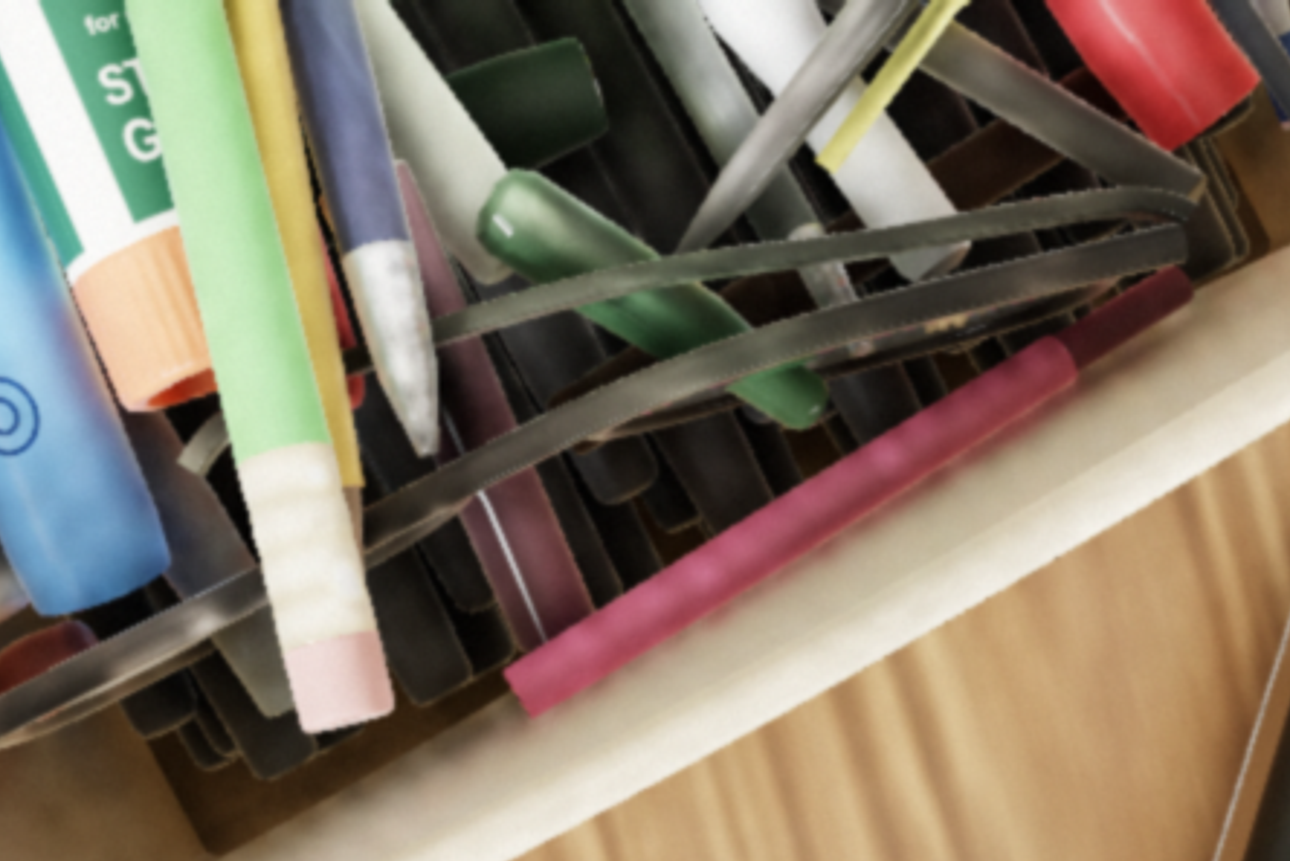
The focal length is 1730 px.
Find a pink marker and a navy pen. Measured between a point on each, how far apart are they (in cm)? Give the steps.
Pink marker: at (931, 436), depth ~ 19.4 cm
Navy pen: at (320, 73), depth ~ 17.5 cm
Difference across the image ~ 7.4 cm
Depth difference = 19.4 - 17.5 = 1.9 cm
Straight-line distance = sqrt(difference across the image**2 + depth difference**2) = sqrt(7.4**2 + 1.9**2) = 7.6 cm
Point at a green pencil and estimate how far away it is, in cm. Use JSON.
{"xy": [288, 427], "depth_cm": 16.3}
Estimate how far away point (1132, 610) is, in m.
0.249
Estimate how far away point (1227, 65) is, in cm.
19.7
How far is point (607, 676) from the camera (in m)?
0.192
